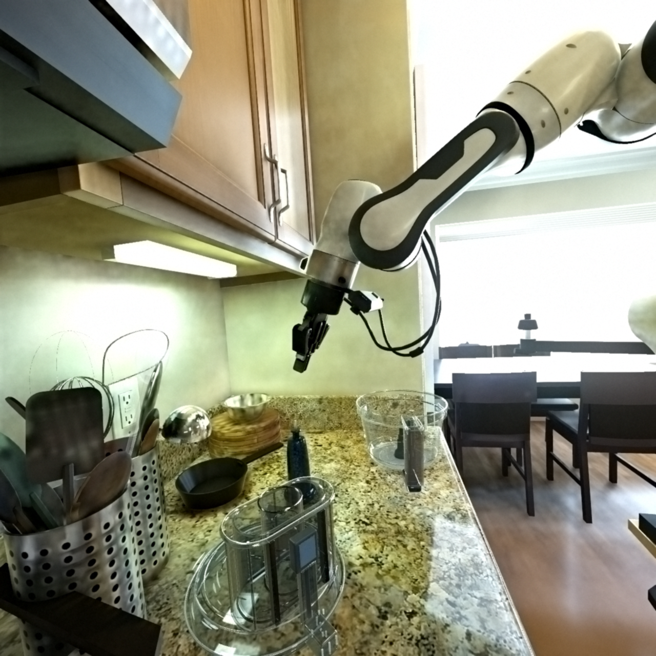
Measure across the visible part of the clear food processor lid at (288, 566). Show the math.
Actual span ~ 20.1 cm
Edge pixels: (198, 566), (344, 566)
Apparent span = 344 - 198 = 146 px
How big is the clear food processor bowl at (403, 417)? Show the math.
Actual span ~ 17.0 cm
Edge pixels: (363, 429), (439, 446)
Apparent span = sqrt((439 - 363)**2 + (446 - 429)**2) = 78 px
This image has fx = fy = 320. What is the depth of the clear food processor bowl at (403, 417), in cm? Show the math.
Depth = focal length * actual span / apparent span = 320 * 17.0 / 78 = 69.7 cm
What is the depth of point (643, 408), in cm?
161.0
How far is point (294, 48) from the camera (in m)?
0.829
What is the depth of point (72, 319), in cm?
53.7
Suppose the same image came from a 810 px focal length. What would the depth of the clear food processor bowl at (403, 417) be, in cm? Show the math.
Depth = focal length * actual span / apparent span = 810 * 17.0 / 78 = 176.5 cm
